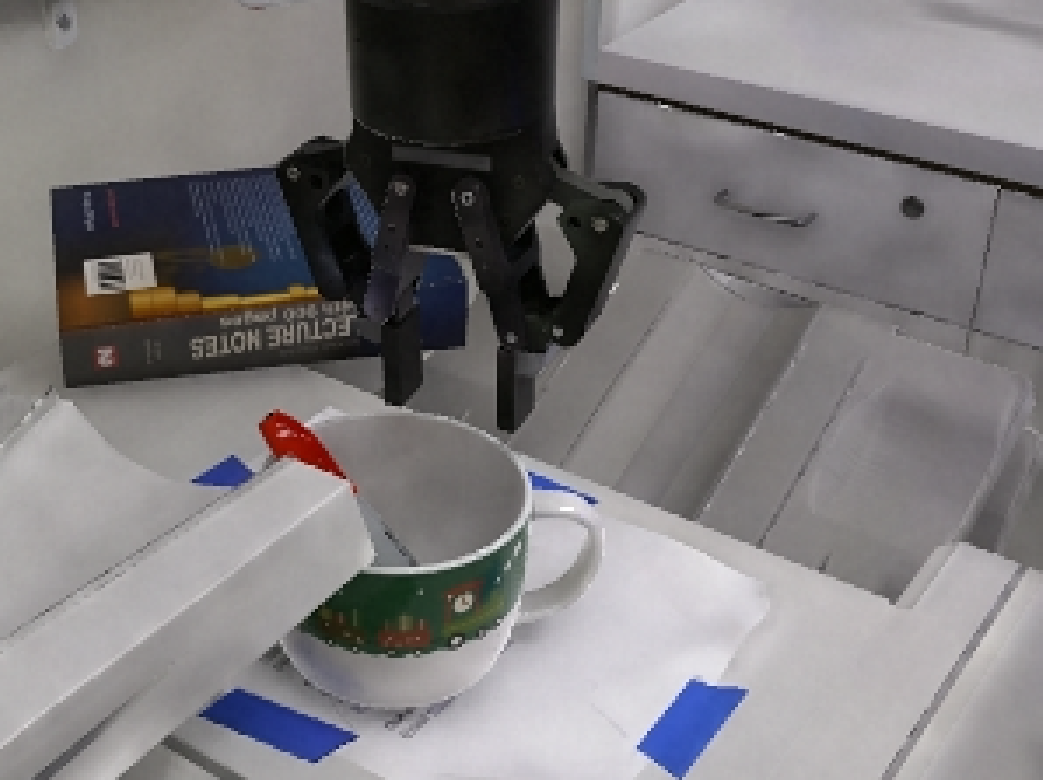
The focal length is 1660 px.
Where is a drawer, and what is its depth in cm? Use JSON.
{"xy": [918, 264], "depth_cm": 171.3}
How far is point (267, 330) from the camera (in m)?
0.97
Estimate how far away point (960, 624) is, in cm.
77.7
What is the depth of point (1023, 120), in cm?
165.5
